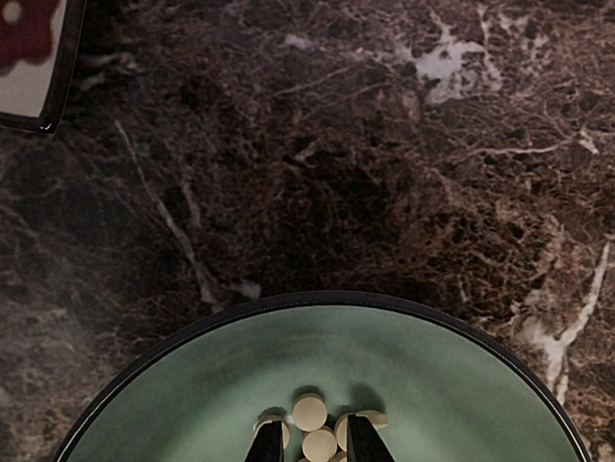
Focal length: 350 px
fingertips to the pill located at x=311, y=409, forward component along the approach axis only? Reply in plain English.
The gripper's remaining advance to be level with the pill located at x=311, y=409 is 21 millimeters.
At what distance from the camera does the surface at x=263, y=136 appear? Reply in plain English.
The surface at x=263, y=136 has a depth from the camera of 130 millimeters.
Quick one: is the surface at x=244, y=375 leftward of the tool tip?
Yes
